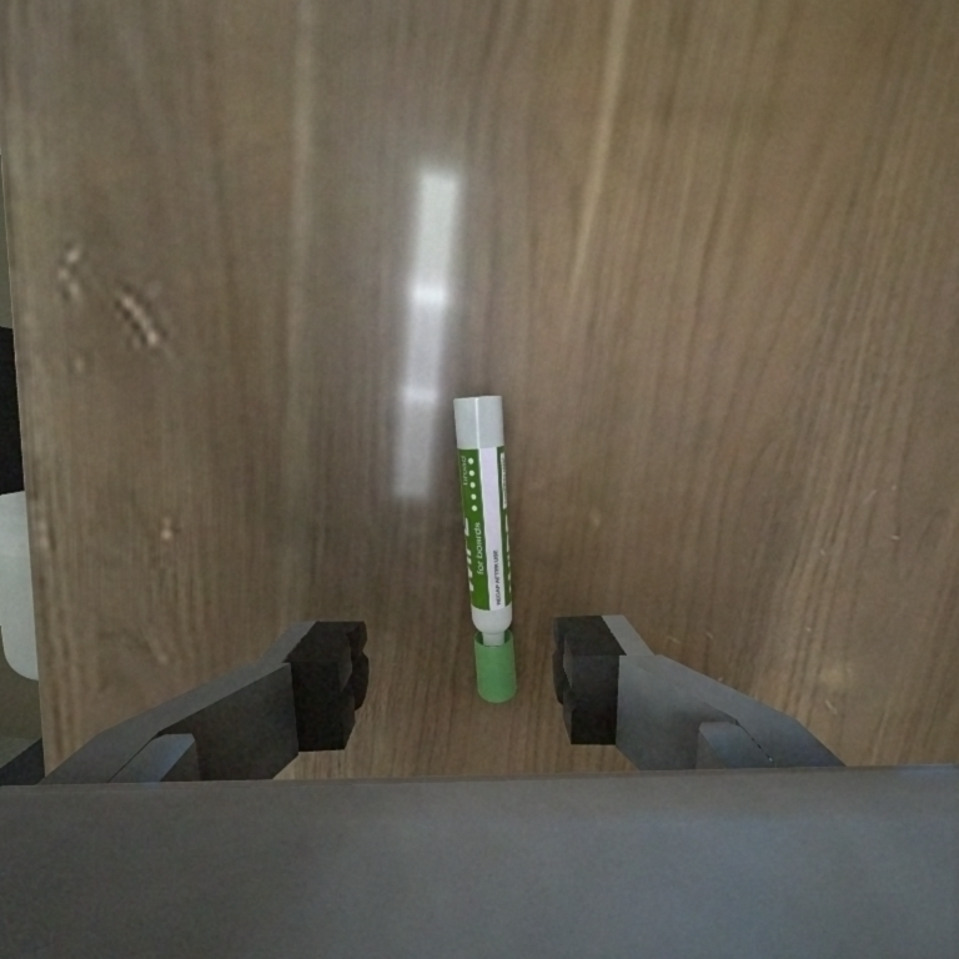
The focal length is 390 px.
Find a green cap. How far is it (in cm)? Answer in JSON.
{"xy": [491, 689], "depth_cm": 15.8}
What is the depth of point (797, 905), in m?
0.025
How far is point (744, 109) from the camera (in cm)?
14.0
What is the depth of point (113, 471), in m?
0.157
